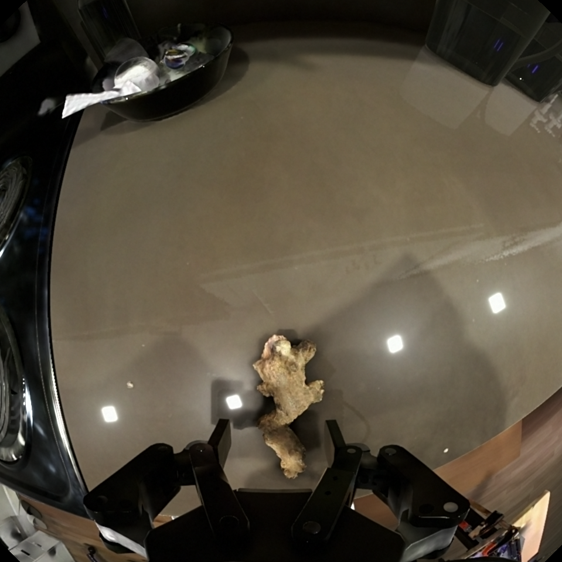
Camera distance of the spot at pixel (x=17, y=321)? around 188 mm
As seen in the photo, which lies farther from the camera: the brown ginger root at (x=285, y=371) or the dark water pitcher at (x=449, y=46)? the dark water pitcher
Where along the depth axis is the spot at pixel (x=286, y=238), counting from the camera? around 198 mm
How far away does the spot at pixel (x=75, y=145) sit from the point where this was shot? around 231 mm
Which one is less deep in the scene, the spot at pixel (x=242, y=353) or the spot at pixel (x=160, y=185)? the spot at pixel (x=242, y=353)
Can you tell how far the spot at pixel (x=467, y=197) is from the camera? around 207 mm
